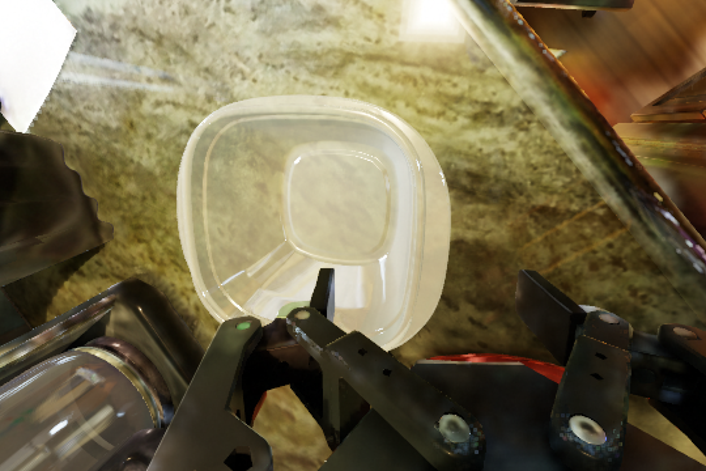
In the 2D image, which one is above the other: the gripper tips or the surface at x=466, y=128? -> The surface at x=466, y=128.
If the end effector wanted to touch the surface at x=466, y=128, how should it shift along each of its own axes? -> 4.5 cm to the right, 7.2 cm up, 8.6 cm forward.
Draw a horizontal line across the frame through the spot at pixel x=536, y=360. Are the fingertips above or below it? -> Above.
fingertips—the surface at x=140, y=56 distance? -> Roughly 31.4 cm.
